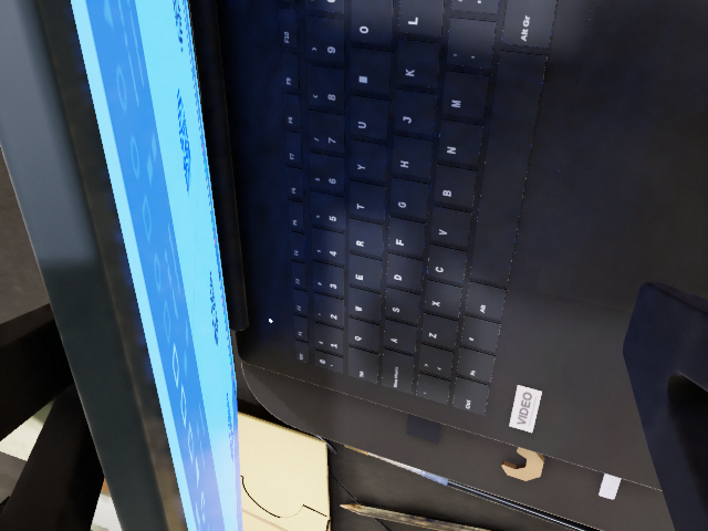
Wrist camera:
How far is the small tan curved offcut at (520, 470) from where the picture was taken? 0.329 meters
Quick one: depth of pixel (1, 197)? 0.416 meters
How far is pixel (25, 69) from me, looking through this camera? 0.052 meters
